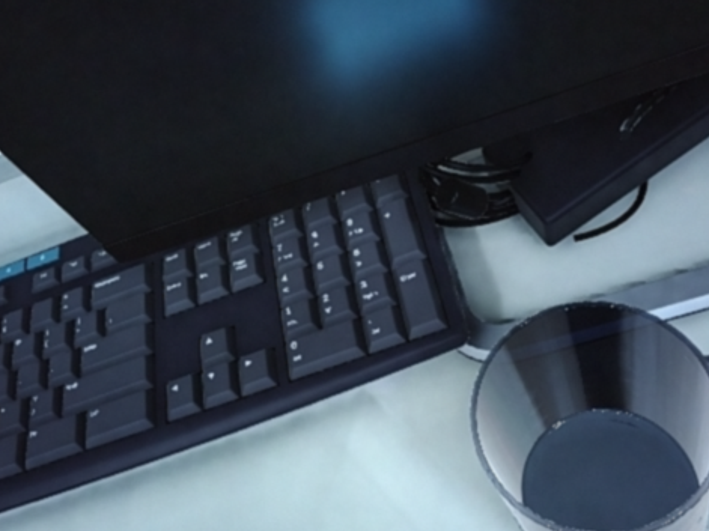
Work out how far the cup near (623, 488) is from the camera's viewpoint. That's 32.1 centimeters.
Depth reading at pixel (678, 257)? Approximately 36.5 centimeters.
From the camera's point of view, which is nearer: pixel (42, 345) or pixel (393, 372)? Pixel (393, 372) sits closer.
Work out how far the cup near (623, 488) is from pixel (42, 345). I'd say 29.5 centimeters.
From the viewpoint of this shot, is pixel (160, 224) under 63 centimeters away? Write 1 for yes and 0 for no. 1
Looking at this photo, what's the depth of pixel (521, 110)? Estimated at 31.4 centimeters.
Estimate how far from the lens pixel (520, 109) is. It's 31.3 centimeters away.
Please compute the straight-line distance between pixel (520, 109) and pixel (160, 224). Just about 15.7 centimeters.
